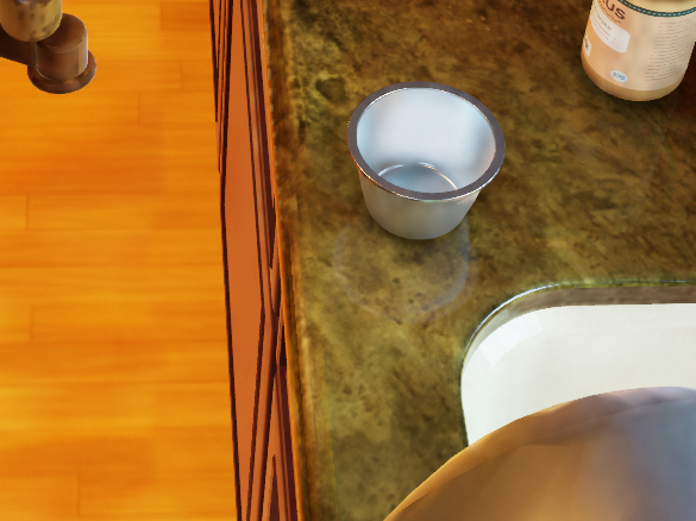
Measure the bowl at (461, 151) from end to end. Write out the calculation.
True size ≈ 9.0 cm
Opposite edges: (405, 82), (454, 228)
Apparent size = √((454 - 405)² + (228 - 82)²) = 154 px
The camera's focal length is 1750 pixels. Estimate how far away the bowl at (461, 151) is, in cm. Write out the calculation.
Distance from the camera = focal length · true size / apparent size = 1750 · 9.0 / 154 = 102.3 cm
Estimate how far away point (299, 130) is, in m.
1.081
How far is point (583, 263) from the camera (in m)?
1.018
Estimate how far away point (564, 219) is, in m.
1.040
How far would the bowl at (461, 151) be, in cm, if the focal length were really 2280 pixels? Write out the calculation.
Distance from the camera = focal length · true size / apparent size = 2280 · 9.0 / 154 = 133.2 cm
